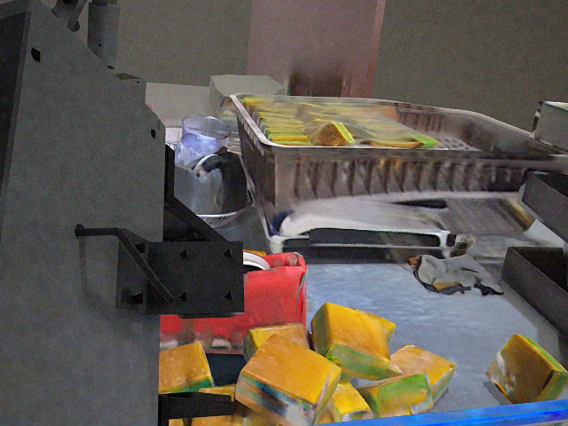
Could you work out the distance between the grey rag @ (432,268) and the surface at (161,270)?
84.5 cm
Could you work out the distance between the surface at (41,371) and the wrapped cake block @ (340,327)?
48.5 cm
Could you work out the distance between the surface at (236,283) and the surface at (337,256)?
82.8 cm
